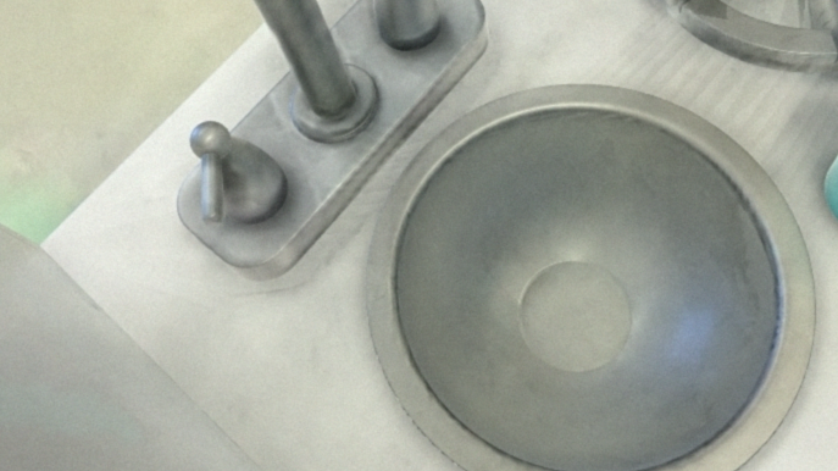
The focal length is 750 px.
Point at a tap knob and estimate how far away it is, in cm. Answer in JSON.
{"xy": [414, 29], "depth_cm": 31.0}
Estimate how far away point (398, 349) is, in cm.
28.0
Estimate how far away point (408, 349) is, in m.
0.281
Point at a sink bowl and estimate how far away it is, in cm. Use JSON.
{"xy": [511, 281], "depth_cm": 34.8}
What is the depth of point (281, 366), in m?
0.288
